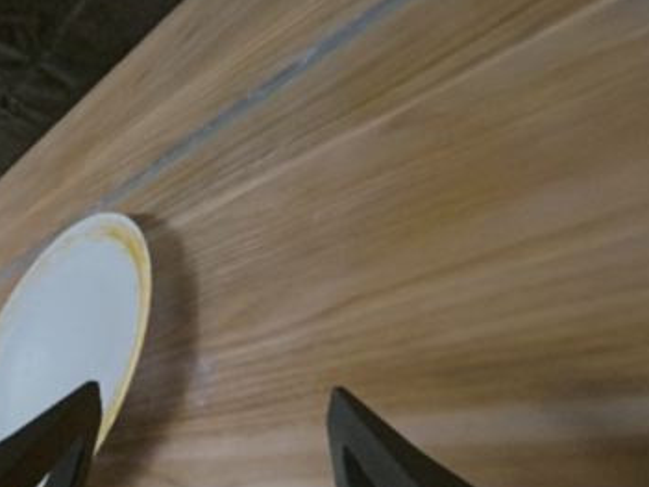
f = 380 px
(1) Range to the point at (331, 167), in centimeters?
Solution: 25.5 cm
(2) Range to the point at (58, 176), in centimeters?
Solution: 47.4 cm
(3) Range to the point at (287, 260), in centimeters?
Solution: 24.0 cm
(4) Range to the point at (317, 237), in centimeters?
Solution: 23.8 cm
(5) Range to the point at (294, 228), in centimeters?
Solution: 24.8 cm
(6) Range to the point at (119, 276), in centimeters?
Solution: 28.5 cm
